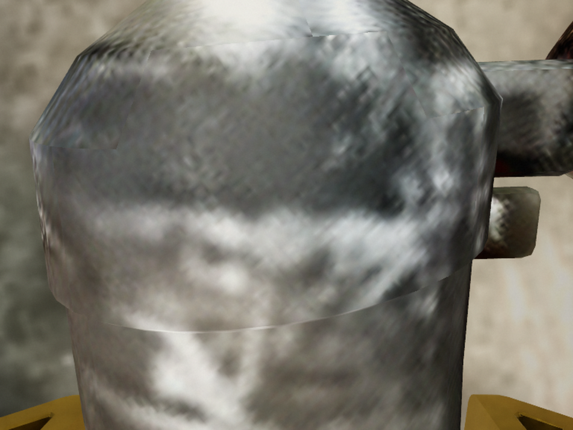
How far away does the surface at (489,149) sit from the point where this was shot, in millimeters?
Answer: It's about 63 mm away.
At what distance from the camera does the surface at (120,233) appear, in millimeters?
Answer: Looks like 53 mm.
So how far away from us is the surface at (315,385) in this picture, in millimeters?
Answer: Close to 57 mm.
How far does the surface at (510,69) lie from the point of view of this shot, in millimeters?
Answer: About 78 mm from the camera.
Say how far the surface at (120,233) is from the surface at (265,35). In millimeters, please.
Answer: Approximately 22 mm.
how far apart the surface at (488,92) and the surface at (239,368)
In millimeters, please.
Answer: About 39 mm, straight-line.
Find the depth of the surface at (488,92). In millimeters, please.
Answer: That's 62 mm.
